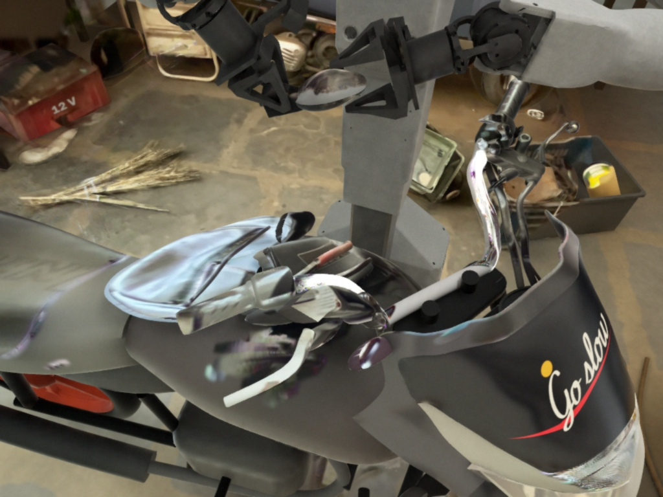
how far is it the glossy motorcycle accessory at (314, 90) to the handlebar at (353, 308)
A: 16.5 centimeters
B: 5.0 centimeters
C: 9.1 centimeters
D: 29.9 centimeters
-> D
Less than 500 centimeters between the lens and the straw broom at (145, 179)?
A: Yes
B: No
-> A
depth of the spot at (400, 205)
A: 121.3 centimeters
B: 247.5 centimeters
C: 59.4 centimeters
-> A
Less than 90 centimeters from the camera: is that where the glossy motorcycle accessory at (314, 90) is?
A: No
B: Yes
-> B
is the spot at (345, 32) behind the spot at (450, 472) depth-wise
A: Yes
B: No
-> A
